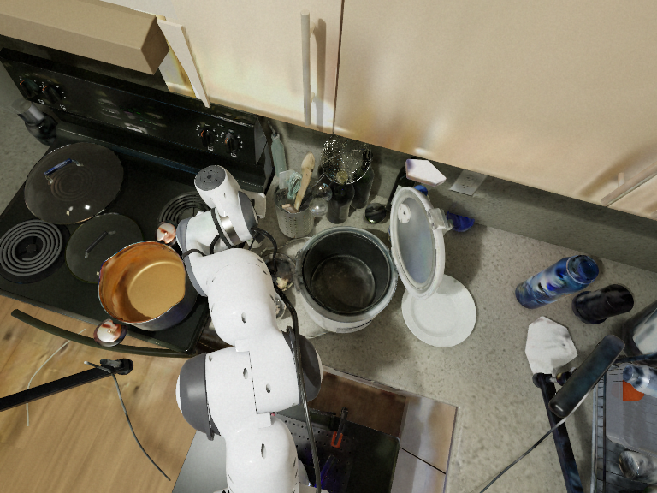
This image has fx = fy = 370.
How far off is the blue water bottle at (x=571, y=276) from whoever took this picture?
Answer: 95.6 cm
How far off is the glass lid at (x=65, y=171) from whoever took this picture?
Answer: 119.3 cm
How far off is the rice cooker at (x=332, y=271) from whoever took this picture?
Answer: 112.9 cm
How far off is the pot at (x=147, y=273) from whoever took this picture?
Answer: 113.1 cm
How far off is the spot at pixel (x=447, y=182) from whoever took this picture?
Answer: 114.5 cm
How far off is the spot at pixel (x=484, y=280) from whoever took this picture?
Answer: 122.1 cm
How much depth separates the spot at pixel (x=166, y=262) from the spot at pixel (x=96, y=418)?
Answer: 69.3 cm
